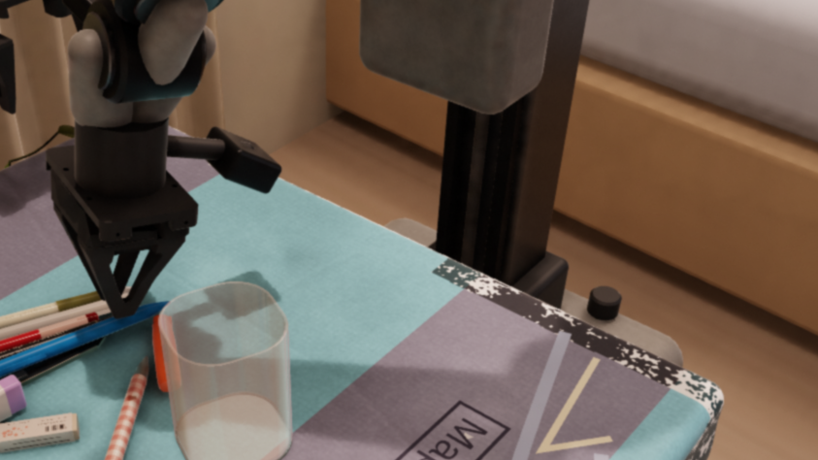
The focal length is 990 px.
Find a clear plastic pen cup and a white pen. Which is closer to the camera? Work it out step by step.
Clear plastic pen cup: pixel (214, 435), depth ≈ 57.7 cm
White pen: pixel (31, 324), depth ≈ 69.8 cm
Depths: 57.7 < 69.8
Answer: clear plastic pen cup
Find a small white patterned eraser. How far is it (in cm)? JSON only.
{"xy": [63, 423], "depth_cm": 62.5}
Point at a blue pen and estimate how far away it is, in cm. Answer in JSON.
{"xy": [33, 358], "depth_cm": 66.7}
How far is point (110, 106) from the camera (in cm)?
57.0
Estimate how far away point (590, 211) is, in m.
1.687
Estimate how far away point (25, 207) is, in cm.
82.9
